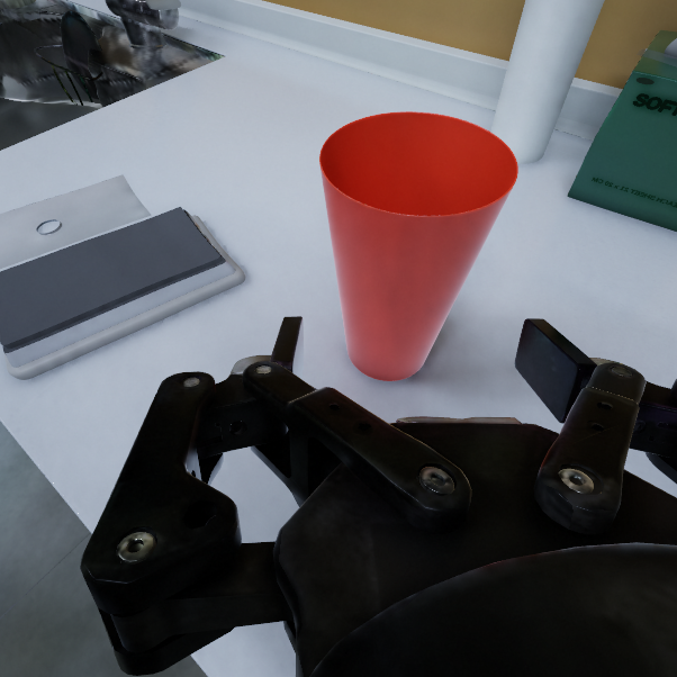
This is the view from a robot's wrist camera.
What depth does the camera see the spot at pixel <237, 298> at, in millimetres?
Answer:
approx. 334mm
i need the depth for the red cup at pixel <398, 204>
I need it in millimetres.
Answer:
approx. 249mm
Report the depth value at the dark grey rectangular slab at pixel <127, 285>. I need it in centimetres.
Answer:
approx. 31.2cm
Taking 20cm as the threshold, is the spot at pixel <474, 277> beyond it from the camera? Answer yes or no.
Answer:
yes
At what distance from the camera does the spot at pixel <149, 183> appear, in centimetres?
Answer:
approx. 43.0cm
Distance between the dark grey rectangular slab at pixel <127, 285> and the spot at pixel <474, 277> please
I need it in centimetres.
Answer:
approx. 27.7cm
